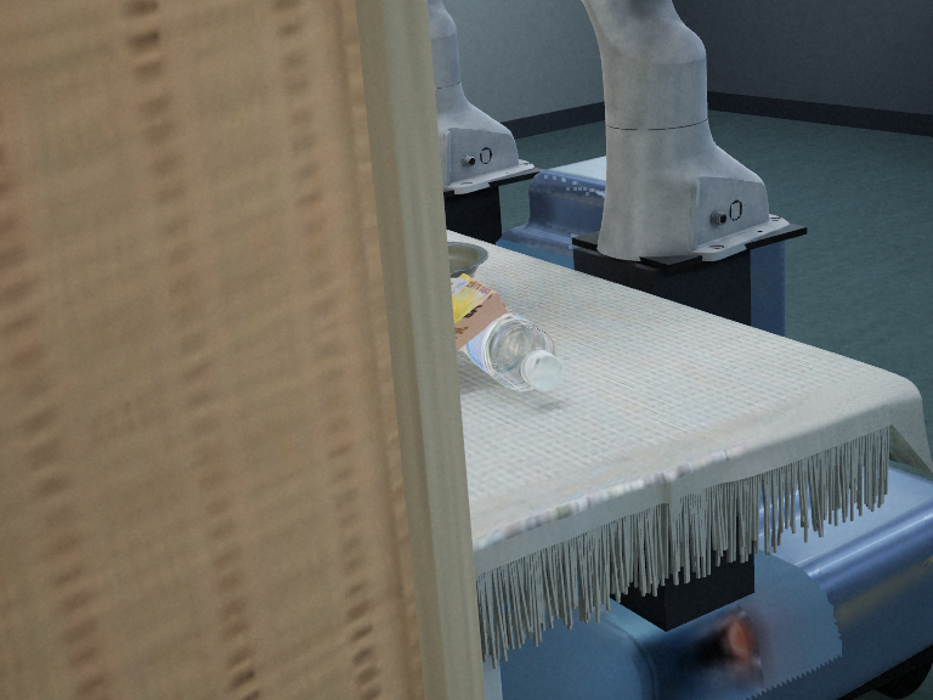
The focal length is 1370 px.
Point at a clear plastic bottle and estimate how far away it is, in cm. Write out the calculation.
Position in the image: (520, 336)
Opposite edges: (491, 376), (531, 322)
Apparent size = sqrt((531 - 491)^2 + (376 - 322)^2) = 67 px
Physical size ≈ 5.6 cm
Depth = focal length * physical size / apparent size = 1370 * 5.6 / 67 = 114.5 cm
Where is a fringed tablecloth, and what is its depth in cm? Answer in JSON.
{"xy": [628, 461], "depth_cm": 99.3}
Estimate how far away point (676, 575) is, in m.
0.994
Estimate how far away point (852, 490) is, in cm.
106.7
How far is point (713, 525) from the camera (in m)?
1.007
